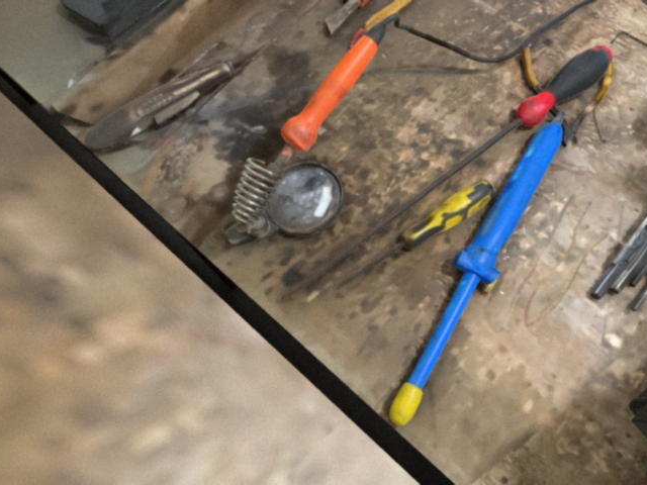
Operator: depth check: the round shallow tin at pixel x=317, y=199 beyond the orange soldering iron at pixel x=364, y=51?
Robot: Yes
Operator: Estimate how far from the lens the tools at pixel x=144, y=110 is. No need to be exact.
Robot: 52 centimetres
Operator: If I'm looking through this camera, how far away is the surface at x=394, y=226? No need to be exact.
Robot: 47 centimetres
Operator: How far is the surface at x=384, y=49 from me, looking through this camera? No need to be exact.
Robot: 54 centimetres
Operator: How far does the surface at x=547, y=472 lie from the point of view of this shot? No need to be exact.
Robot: 40 centimetres
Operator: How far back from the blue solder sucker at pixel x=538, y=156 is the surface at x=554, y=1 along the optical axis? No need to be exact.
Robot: 9 centimetres
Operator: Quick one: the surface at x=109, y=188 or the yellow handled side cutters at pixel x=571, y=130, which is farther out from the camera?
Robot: The surface at x=109, y=188
